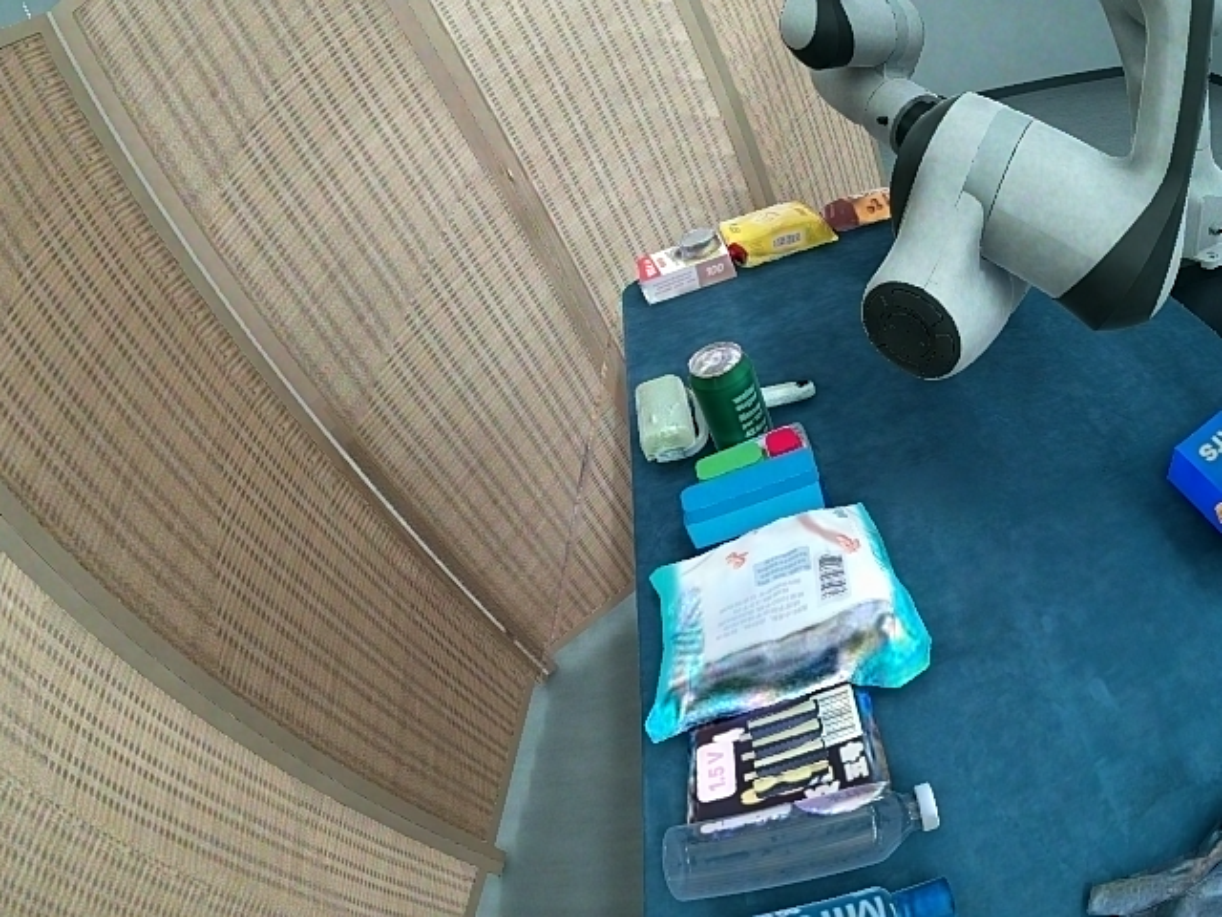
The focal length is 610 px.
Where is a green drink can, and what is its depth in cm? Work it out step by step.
Location: (716, 396)
Endpoints: (698, 404), (757, 381)
Apparent size = √((757 - 698)² + (404 - 381)²) = 63 px
Real size ≈ 6.1 cm
Distance = focal length × real size / apparent size = 610 × 6.1 / 63 = 59.1 cm
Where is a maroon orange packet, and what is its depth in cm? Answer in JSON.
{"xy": [869, 205], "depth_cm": 85.9}
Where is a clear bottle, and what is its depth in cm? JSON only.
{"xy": [820, 847], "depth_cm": 28.6}
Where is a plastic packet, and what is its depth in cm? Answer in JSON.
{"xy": [774, 608], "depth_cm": 41.5}
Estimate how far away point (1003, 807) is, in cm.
28.6
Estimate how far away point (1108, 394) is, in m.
0.458
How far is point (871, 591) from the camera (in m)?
0.395
